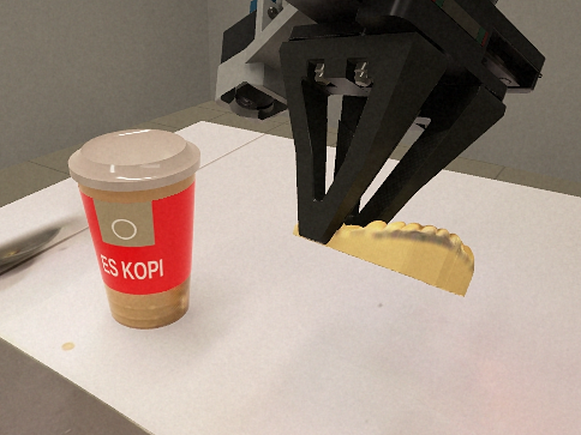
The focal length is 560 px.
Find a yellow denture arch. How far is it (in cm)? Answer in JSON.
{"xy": [421, 263], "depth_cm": 19.4}
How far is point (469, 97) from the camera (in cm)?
20.5
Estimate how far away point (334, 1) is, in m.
0.192
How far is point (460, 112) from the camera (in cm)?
20.6
